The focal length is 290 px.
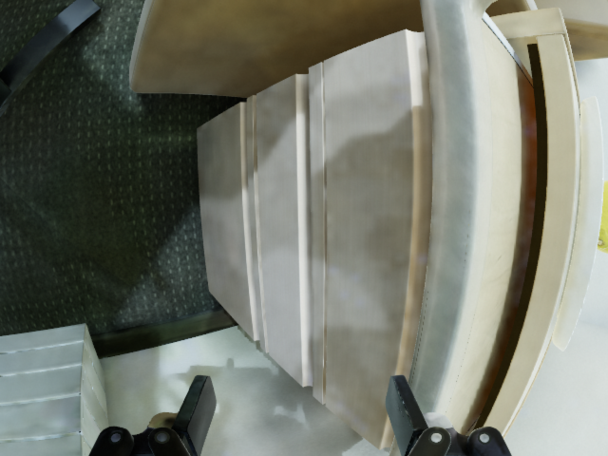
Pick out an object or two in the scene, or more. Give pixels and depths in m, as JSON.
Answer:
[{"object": "white plate", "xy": [589, 234], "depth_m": 0.127}]

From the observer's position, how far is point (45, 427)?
0.18m

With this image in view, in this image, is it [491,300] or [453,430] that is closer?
[453,430]

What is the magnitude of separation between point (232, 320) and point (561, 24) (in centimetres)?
78.5

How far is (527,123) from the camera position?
0.15m

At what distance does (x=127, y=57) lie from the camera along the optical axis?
1.705 ft

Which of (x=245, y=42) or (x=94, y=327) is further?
(x=94, y=327)

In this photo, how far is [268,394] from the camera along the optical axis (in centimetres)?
45.5

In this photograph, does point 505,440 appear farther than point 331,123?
Yes

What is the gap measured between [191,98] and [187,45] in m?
0.34

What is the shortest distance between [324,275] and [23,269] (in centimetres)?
69.2

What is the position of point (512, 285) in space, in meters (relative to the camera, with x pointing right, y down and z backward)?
(0.151, 0.042, -0.170)

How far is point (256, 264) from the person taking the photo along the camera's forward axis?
0.40 m

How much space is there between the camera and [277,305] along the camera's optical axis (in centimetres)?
37.2

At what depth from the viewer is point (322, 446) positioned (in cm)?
34.2

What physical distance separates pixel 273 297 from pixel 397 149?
0.866 ft

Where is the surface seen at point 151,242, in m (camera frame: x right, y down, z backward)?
(-0.370, 0.036, -0.638)

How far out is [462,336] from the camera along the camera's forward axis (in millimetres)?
105
